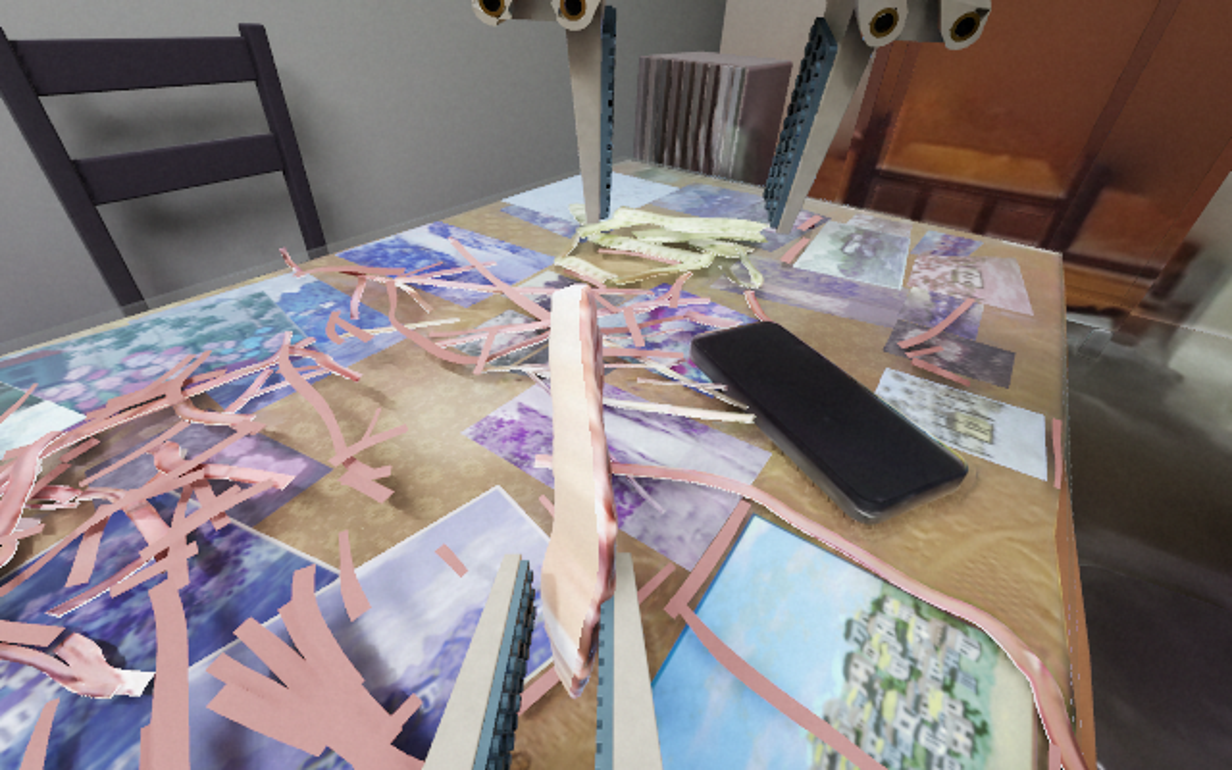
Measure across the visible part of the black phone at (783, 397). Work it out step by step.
Actual size ≈ 18.0 cm
Edges: (697, 335), (927, 502)
Size in pixels = sqrt((927 - 697)^2 + (502 - 335)^2) = 284 px
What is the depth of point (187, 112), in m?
1.029
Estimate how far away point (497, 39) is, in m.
1.554
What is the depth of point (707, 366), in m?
0.370
